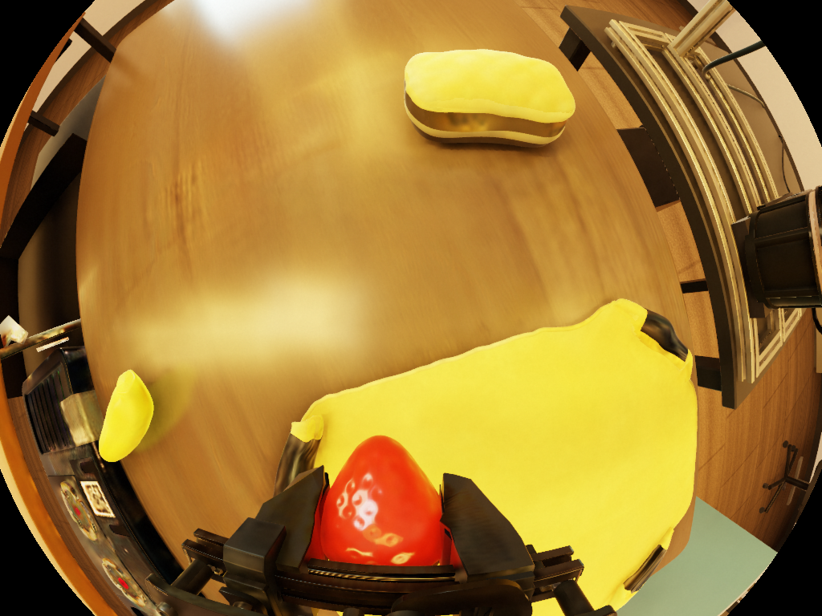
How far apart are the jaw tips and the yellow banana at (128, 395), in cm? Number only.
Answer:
15.4
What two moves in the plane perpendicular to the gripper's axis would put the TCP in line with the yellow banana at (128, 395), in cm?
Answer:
15.1 left / 1.9 up
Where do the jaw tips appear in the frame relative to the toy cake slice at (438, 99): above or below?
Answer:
below
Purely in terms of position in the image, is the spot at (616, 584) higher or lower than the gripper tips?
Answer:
lower
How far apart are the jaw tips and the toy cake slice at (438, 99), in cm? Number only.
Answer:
16.7
